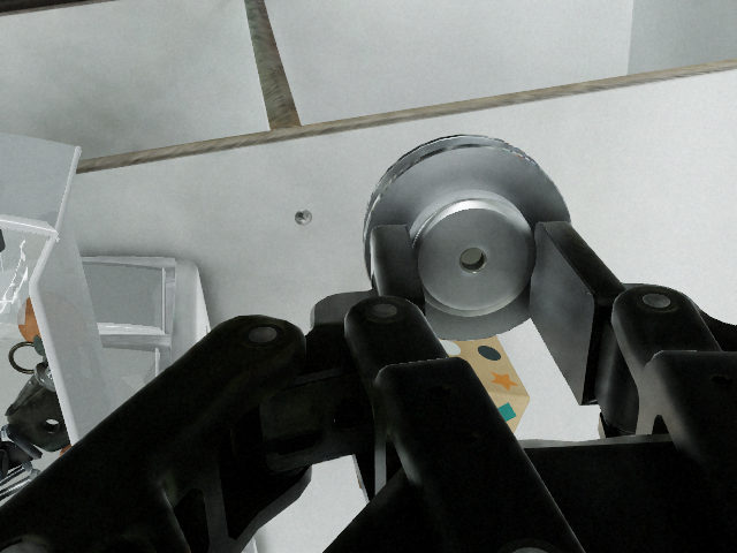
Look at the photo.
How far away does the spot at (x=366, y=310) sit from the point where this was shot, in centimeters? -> Its depth is about 12.0 cm.
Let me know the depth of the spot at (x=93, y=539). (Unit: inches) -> Close to 3.0 in.
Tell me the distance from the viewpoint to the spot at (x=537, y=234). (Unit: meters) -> I'd estimate 0.162 m.
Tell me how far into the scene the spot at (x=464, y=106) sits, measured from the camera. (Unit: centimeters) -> Maybe 31.7 cm.
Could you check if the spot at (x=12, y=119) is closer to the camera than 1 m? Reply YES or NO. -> YES
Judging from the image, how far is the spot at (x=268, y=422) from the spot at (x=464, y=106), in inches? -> Roughly 9.1 in.
